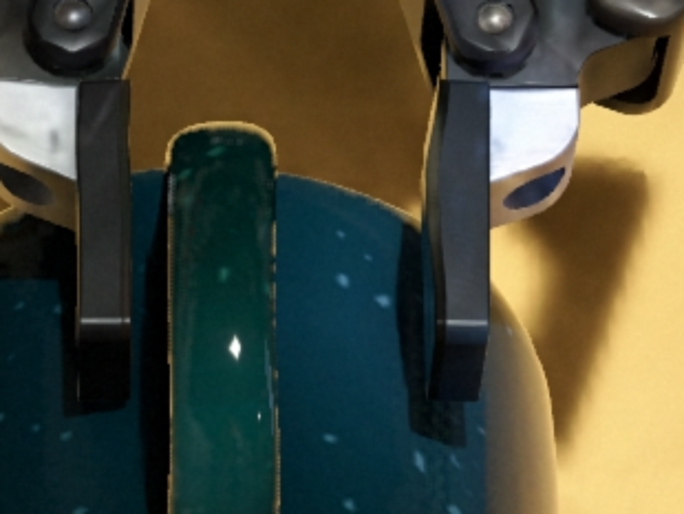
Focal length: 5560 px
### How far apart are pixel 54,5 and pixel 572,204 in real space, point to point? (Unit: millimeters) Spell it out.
One hundred seventy-four millimetres

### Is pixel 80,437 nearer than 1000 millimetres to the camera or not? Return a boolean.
True

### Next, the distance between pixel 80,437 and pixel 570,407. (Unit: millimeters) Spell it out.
One hundred forty-eight millimetres

